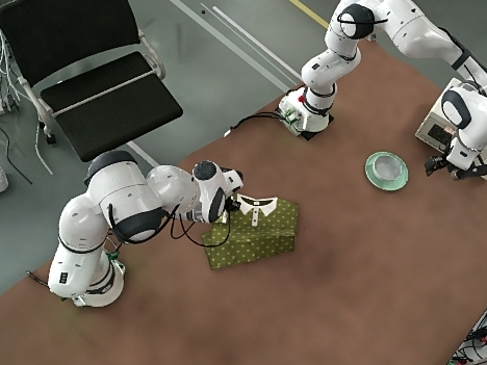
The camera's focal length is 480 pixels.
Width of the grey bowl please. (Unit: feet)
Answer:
0.4
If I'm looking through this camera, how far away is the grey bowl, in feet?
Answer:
6.7
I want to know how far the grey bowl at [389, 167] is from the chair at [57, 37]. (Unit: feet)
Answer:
5.2
